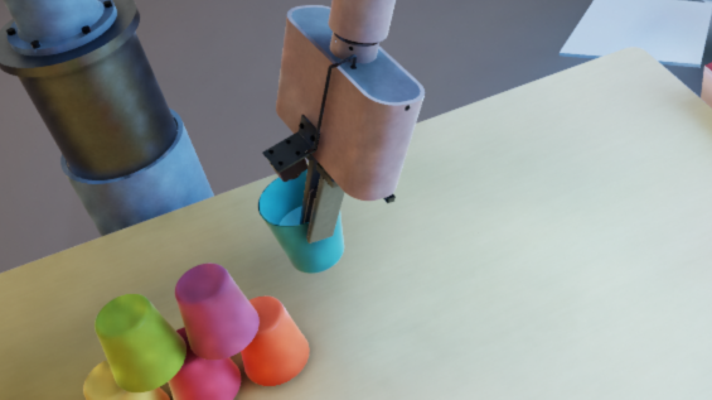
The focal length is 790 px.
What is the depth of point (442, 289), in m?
0.964
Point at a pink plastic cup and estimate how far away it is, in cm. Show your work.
Position in the image: (216, 307)
Opposite edges: (203, 263), (231, 355)
Size in the image = sqrt((231 - 203)^2 + (355 - 263)^2) = 96 px
Physical size ≈ 10.0 cm
Distance from the camera = focal length * physical size / size in the image = 790 * 10.0 / 96 = 82.3 cm
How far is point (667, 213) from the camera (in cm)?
101.6
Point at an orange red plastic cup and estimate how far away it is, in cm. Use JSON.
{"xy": [269, 362], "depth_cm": 86.6}
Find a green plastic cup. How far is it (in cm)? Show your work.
Position in the image: (143, 346)
Opposite edges: (102, 307), (167, 380)
Size in the image = sqrt((167 - 102)^2 + (380 - 307)^2) = 98 px
Physical size ≈ 10.0 cm
Distance from the camera = focal length * physical size / size in the image = 790 * 10.0 / 98 = 80.6 cm
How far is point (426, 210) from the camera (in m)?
1.070
